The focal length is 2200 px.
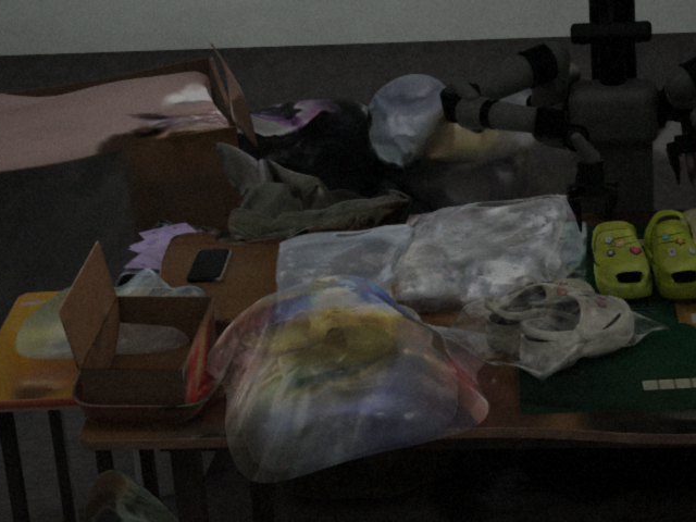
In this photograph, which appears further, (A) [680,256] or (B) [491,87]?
(B) [491,87]

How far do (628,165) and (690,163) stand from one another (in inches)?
26.15

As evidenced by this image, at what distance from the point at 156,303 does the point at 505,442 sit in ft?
2.596

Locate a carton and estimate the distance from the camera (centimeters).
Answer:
[103, 374], 417.0 centimeters

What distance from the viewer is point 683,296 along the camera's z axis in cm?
443.7

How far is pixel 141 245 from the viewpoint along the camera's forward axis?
5271 mm

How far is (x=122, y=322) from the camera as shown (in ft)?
14.720

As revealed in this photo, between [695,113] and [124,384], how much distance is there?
138.1 centimetres

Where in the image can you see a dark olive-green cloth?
(280,214)

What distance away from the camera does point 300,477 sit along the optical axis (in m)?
5.178

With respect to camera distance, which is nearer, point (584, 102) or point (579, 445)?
point (579, 445)

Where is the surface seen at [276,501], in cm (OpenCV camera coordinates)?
(-16.6, 56.2, 512.7)

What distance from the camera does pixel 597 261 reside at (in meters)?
4.509

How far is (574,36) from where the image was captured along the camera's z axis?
488.3 cm

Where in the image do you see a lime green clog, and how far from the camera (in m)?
(620, 276), 4.504 m

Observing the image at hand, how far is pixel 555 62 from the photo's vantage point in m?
4.885

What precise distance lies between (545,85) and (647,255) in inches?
20.78

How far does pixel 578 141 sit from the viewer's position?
455.4 centimetres

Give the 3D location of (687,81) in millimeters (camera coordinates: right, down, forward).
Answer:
(743, -394, 4801)

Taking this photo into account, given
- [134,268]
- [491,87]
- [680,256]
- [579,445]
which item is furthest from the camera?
[134,268]
